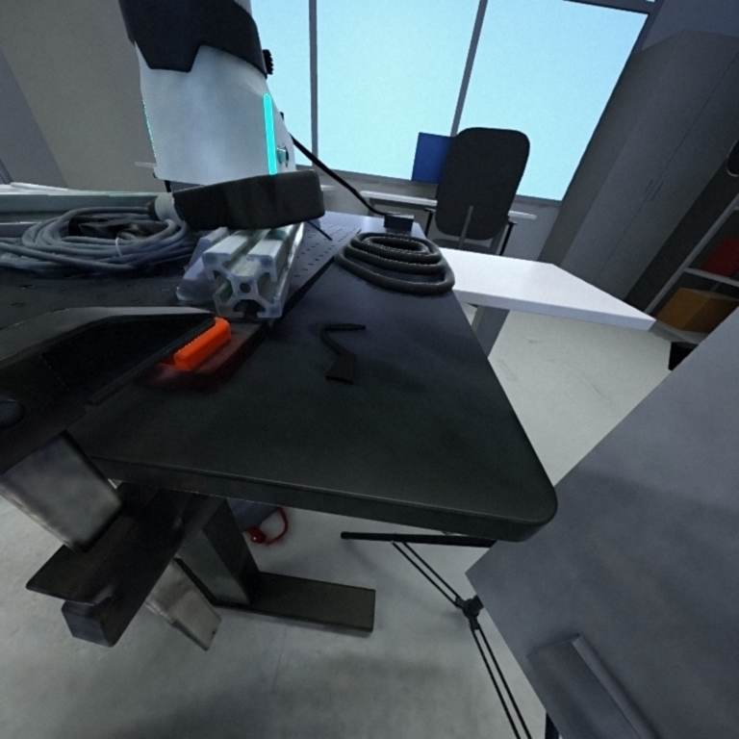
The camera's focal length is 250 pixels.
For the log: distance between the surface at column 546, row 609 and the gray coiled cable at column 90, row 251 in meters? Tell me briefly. 0.499 meters
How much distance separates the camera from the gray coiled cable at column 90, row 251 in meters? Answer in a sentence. I'd say 0.188 meters.
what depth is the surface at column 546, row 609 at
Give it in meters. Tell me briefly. Somewhere near 0.245 meters.
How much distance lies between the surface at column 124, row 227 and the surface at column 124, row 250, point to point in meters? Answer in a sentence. It's about 0.039 meters.
